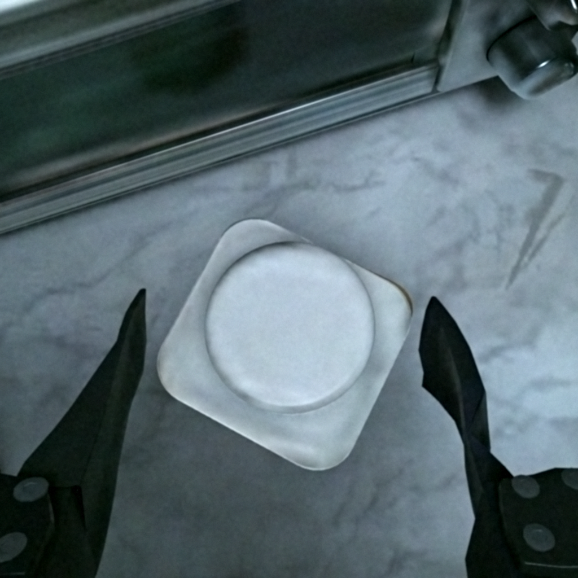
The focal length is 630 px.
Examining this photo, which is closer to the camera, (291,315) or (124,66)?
(291,315)

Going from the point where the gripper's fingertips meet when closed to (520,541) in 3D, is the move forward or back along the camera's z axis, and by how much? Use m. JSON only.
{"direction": "back", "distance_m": 0.070}

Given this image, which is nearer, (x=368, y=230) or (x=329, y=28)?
(x=329, y=28)

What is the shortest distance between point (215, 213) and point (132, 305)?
0.711ft

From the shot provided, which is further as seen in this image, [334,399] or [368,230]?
[368,230]

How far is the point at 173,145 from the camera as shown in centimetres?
30.2

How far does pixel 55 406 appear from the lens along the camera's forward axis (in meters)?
0.343

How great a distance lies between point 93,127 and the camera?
0.269 metres

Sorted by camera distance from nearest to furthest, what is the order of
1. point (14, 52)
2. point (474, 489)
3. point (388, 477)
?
point (474, 489) → point (14, 52) → point (388, 477)

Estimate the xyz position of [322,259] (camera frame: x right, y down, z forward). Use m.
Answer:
(0.008, -0.007, 0.154)

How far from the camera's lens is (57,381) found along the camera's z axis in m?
0.345

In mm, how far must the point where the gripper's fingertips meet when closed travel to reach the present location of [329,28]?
147

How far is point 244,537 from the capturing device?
33.0 cm

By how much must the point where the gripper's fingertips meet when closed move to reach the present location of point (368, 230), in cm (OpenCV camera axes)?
(4.6, -4.1, 19.2)

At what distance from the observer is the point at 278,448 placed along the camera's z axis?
0.171 meters

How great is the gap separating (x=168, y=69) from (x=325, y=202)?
0.444 ft

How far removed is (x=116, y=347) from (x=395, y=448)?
233 mm

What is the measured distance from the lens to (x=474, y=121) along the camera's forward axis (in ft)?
1.196

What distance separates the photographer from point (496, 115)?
1.197 ft

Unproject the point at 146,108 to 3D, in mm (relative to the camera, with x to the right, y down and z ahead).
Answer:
(-60, -76, 268)

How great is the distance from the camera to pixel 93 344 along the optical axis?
348 mm

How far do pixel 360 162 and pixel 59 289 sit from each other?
0.185 metres

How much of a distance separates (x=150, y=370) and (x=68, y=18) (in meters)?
0.234

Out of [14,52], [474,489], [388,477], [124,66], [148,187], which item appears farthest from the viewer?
[148,187]

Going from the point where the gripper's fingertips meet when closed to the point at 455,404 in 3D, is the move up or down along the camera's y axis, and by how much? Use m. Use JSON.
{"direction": "down", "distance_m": 0.019}

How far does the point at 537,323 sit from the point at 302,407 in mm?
238

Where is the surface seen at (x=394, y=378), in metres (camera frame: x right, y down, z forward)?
(0.057, 0.049, 0.342)
